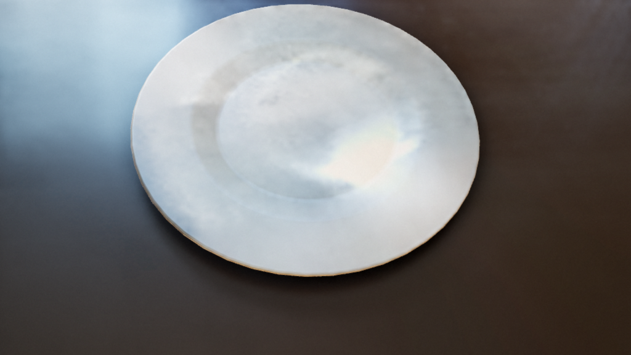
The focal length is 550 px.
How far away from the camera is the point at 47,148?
263 mm

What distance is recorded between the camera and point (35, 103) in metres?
0.28

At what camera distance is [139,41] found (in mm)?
308

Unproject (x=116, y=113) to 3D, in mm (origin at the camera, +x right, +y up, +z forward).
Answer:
(-100, 32, 278)

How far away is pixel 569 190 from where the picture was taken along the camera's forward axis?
0.874 ft

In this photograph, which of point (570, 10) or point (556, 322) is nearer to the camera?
point (556, 322)

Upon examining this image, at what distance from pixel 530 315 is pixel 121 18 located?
26.4 cm

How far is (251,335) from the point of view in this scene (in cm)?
21.8

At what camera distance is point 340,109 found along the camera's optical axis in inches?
11.18

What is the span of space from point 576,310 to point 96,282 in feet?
0.65

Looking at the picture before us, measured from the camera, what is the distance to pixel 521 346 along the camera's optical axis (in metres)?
0.22

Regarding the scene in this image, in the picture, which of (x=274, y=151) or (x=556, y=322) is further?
(x=274, y=151)

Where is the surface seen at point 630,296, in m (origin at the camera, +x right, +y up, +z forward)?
(0.135, -0.051, 0.237)

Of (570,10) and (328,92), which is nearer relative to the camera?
(328,92)

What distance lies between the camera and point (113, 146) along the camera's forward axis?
266mm

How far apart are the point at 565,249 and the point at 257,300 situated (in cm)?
13.8

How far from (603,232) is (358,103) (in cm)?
13.1
